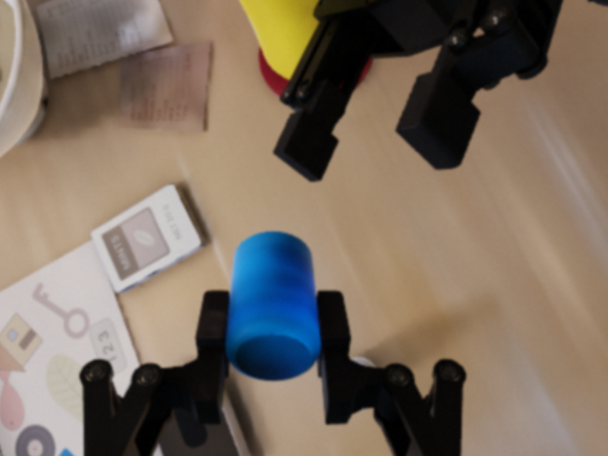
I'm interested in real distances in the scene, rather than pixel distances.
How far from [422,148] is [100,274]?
1.140 ft

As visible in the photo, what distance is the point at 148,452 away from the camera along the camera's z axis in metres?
0.115

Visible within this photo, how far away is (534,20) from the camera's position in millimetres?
118

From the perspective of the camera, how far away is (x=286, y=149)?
155 millimetres

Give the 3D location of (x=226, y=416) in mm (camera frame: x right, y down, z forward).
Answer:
(-57, 139, 351)

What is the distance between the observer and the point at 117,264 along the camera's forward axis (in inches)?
15.17

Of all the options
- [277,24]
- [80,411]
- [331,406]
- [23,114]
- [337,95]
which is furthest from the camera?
[80,411]

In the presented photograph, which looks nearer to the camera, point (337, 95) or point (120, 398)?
point (120, 398)

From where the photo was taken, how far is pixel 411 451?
0.358ft

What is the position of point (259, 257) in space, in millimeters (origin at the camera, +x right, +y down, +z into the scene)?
(-13, 9, 139)

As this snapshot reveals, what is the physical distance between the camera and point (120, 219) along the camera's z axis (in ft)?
1.275

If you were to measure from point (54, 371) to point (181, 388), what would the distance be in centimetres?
34.3

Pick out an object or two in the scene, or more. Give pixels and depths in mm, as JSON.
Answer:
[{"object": "small white box", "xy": [155, 243], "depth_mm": 381}, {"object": "pink paper slip", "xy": [174, 91], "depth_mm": 398}, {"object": "white paper slip", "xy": [87, 30], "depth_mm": 419}]

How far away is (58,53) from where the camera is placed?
422 millimetres

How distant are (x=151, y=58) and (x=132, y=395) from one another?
0.360 meters

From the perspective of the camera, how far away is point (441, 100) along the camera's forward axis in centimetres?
11.6

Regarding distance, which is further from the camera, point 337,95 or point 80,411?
point 80,411

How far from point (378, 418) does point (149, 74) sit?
0.365 metres
